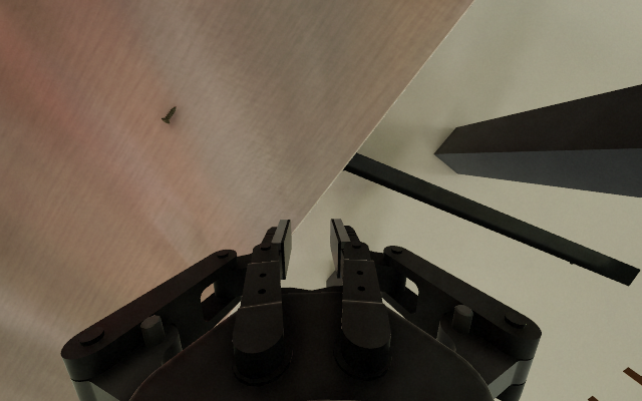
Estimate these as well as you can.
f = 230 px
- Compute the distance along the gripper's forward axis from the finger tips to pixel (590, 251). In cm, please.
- 8.8 centimeters
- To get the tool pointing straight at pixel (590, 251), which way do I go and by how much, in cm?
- Right by 32.5 centimeters / down by 6.7 centimeters
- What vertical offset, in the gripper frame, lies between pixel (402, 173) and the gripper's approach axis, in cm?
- Up by 2.0 centimeters
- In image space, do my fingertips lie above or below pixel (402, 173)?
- Below
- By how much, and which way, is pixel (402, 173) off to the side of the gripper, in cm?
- Right by 10.5 centimeters
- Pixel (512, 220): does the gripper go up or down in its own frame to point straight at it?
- Down
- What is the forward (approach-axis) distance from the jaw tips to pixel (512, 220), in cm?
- 10.1 centimeters
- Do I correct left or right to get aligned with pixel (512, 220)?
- Right
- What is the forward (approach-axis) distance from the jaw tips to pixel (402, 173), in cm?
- 11.8 centimeters
